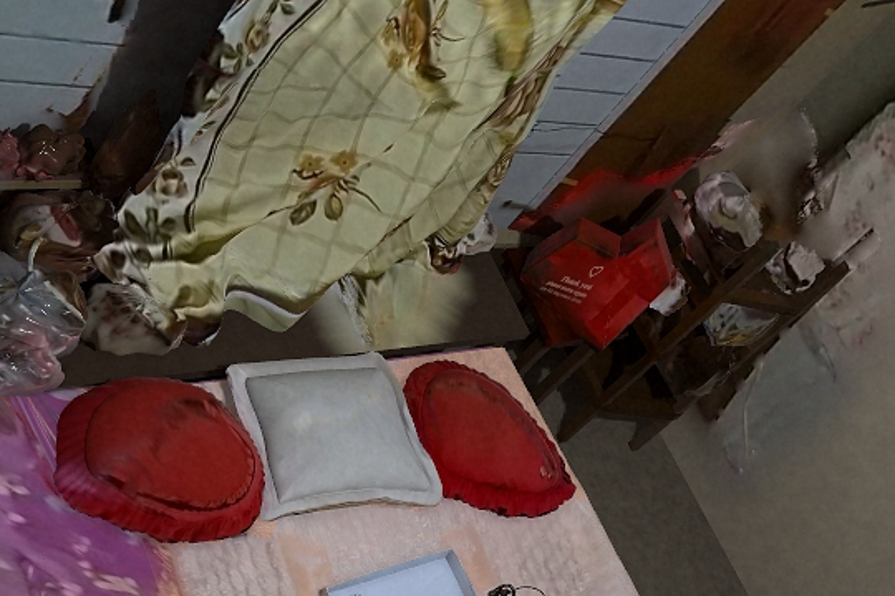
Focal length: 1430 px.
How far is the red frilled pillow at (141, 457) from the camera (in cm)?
283.9
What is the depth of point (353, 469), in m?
3.051
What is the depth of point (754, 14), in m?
3.546
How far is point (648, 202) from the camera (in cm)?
411.7
